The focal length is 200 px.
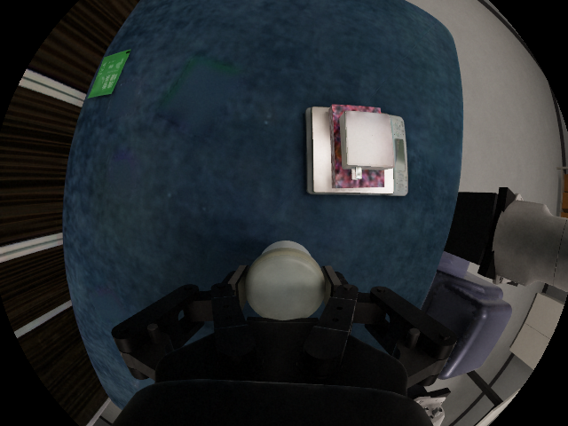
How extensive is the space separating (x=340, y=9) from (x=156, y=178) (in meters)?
0.40

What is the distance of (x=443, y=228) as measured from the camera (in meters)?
0.24

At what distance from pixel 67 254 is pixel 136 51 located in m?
0.44

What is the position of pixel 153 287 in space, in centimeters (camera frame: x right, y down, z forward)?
(-20.0, 11.5, 25.4)

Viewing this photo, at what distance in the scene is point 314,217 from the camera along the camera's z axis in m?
0.24

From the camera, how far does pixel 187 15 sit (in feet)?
0.69

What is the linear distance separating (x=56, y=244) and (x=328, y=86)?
0.96 meters

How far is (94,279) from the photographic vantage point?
0.26 meters

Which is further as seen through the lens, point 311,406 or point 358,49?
point 358,49

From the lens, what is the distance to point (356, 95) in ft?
0.74

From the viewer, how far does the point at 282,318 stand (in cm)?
12.7

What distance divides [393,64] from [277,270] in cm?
32.3

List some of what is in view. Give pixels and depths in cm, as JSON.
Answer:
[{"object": "white block", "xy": [373, 139], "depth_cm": 16.7}, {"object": "green packet", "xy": [112, 73], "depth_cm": 21.6}, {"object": "pink patterned box", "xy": [378, 176], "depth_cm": 19.7}]

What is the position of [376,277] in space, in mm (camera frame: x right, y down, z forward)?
(125, 86, 245)

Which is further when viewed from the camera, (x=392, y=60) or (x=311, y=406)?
(x=392, y=60)

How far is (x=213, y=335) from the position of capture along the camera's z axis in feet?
0.21

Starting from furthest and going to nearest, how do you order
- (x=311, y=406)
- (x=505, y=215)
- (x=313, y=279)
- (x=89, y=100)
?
(x=89, y=100)
(x=505, y=215)
(x=313, y=279)
(x=311, y=406)

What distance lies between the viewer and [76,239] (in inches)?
9.96
